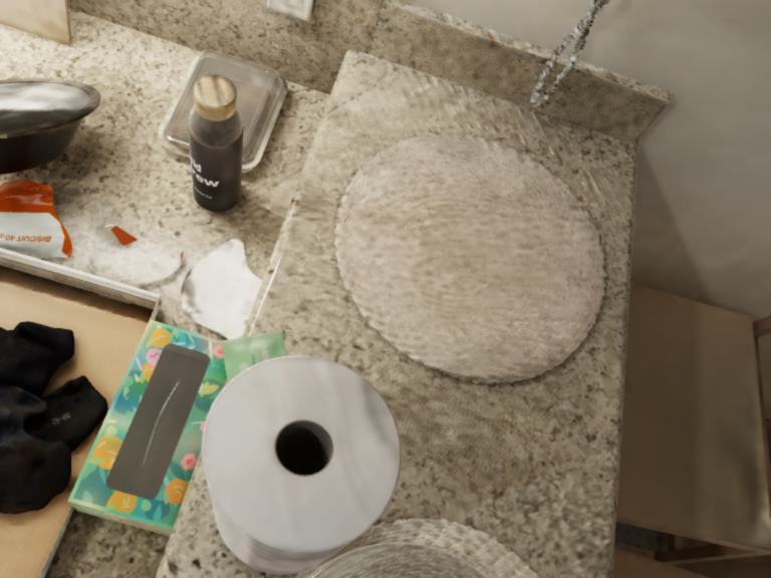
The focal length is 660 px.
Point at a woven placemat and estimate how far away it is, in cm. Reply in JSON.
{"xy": [507, 228], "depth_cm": 95.1}
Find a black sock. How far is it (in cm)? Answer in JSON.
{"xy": [39, 346], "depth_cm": 81.6}
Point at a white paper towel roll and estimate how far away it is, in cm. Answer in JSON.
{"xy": [293, 505], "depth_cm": 46.7}
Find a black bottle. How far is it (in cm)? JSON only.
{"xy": [215, 155], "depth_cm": 86.9}
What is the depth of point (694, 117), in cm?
103.4
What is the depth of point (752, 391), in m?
1.294
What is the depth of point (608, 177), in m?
1.039
